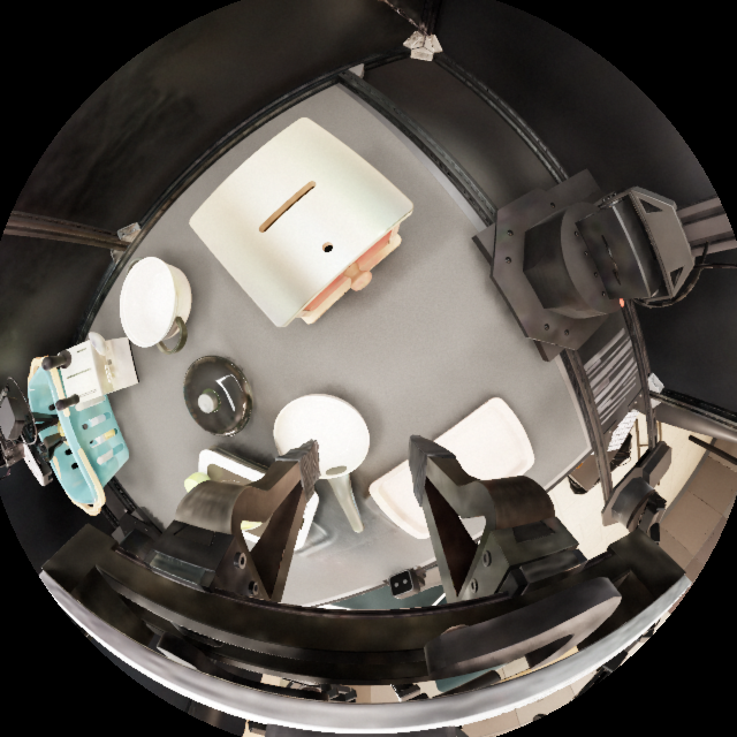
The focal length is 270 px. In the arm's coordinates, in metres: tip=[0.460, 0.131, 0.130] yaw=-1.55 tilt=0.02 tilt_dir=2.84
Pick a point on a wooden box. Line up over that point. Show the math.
Wooden box: pixel (303, 228)
Going straight down, the gripper lands at: (368, 371)
Offset right in the picture ≈ -0.050 m
Offset up in the picture ≈ 0.137 m
Picture right, in the arm's axes = (cos(yaw), sin(yaw)) = (cos(-1.55), sin(-1.55)) = (0.021, -1.000)
Picture up, in the arm's axes = (-sin(yaw), cos(yaw)) = (1.000, 0.021)
Move = offset right × picture right + offset up × picture up = -0.050 × (0.021, -1.000) + 0.137 × (1.000, 0.021) = (0.136, 0.053) m
Target = tip + move = (0.460, 0.131) + (0.136, 0.053) = (0.596, 0.184) m
Distance to move = √(0.136² + 0.053²) = 0.146 m
Already lined up (within 0.02 m)? 0.146 ≥ 0.02, so no
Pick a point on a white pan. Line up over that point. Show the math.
White pan: pixel (316, 422)
Going straight down, the gripper lands at: (368, 371)
Offset right in the picture ≈ -0.066 m
Offset up in the picture ≈ -0.065 m
Picture right, in the arm's axes = (cos(yaw), sin(yaw)) = (cos(-1.55), sin(-1.55)) = (0.021, -1.000)
Picture up, in the arm's axes = (-sin(yaw), cos(yaw)) = (1.000, 0.021)
Move = offset right × picture right + offset up × picture up = -0.066 × (0.021, -1.000) + (-0.065) × (1.000, 0.021) = (-0.066, 0.065) m
Target = tip + move = (0.460, 0.131) + (-0.066, 0.065) = (0.394, 0.196) m
Distance to move = √((-0.066)² + 0.065²) = 0.093 m
Already lined up (within 0.02 m)? 0.093 ≥ 0.02, so no
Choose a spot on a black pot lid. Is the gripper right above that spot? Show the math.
Black pot lid: pixel (211, 380)
Going straight down, the gripper lands at: (368, 371)
Offset right in the picture ≈ -0.203 m
Offset up in the picture ≈ -0.008 m
Picture right, in the arm's axes = (cos(yaw), sin(yaw)) = (cos(-1.55), sin(-1.55)) = (0.021, -1.000)
Picture up, in the arm's axes = (-sin(yaw), cos(yaw)) = (1.000, 0.021)
Move = offset right × picture right + offset up × picture up = -0.203 × (0.021, -1.000) + (-0.008) × (1.000, 0.021) = (-0.012, 0.203) m
Target = tip + move = (0.460, 0.131) + (-0.012, 0.203) = (0.448, 0.334) m
Distance to move = √((-0.012)² + 0.203²) = 0.203 m
Lined up (within 0.02 m)? 0.203 ≥ 0.02, so no
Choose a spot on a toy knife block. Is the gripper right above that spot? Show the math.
Toy knife block: pixel (89, 365)
Going straight down, the gripper lands at: (368, 371)
Offset right in the picture ≈ -0.366 m
Offset up in the picture ≈ 0.029 m
Picture right, in the arm's axes = (cos(yaw), sin(yaw)) = (cos(-1.55), sin(-1.55)) = (0.021, -1.000)
Picture up, in the arm's axes = (-sin(yaw), cos(yaw)) = (1.000, 0.021)
Move = offset right × picture right + offset up × picture up = -0.366 × (0.021, -1.000) + 0.029 × (1.000, 0.021) = (0.021, 0.367) m
Target = tip + move = (0.460, 0.131) + (0.021, 0.367) = (0.481, 0.498) m
Distance to move = √(0.021² + 0.367²) = 0.368 m
Lined up (within 0.02 m)? 0.368 ≥ 0.02, so no
